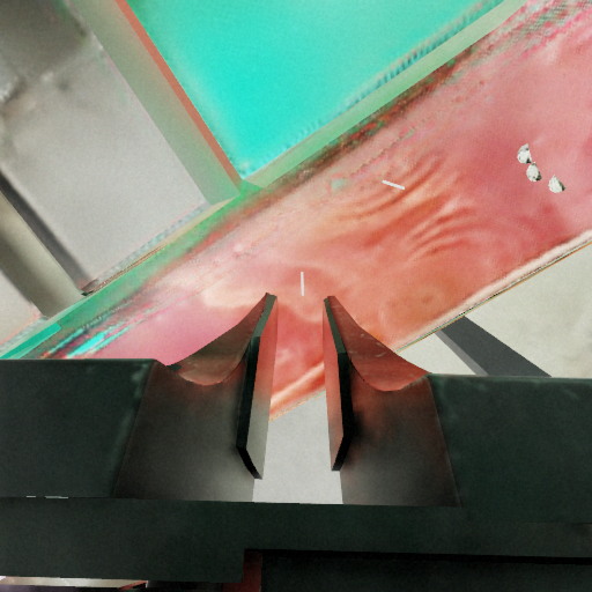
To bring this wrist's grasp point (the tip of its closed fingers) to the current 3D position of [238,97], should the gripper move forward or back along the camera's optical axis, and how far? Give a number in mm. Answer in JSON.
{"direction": "back", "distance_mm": 59}

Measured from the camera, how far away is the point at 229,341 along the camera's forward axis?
95 millimetres

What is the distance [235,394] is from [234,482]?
0.069 ft

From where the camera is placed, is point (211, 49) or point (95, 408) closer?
point (95, 408)

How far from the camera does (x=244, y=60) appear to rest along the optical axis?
0.083 m

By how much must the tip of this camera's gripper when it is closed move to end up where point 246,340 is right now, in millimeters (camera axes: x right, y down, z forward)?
(-14, 13, -47)

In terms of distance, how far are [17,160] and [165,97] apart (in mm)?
48

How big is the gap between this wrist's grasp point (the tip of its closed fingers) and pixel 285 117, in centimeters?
7.1

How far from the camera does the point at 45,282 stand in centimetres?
10.3

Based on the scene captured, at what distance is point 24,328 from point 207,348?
53mm

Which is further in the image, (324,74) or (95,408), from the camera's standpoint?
(324,74)

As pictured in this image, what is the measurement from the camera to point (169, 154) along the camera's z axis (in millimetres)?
84

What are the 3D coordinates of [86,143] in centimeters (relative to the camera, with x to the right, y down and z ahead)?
(-5.0, -3.6, 8.4)

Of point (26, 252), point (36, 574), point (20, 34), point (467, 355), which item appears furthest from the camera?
point (467, 355)

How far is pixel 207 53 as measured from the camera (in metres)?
0.082

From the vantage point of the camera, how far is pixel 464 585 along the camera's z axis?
0.086 feet

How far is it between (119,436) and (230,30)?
9.0 centimetres

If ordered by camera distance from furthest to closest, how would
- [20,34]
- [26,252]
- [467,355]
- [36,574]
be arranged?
[467,355]
[26,252]
[20,34]
[36,574]

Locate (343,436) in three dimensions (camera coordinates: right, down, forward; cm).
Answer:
(1.1, 3.2, 8.1)

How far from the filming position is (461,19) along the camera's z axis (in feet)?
0.274

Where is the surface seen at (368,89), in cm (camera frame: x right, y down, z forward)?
(1.8, -5.1, 8.8)

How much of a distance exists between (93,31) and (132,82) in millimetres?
11

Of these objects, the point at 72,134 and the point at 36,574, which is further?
the point at 72,134

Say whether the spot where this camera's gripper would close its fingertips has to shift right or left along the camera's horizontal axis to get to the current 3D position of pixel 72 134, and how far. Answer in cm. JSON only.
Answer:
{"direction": "left", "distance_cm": 5.4}

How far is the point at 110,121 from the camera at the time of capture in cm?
8.3

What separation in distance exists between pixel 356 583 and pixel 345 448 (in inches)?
2.72

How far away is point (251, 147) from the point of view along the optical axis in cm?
8.6
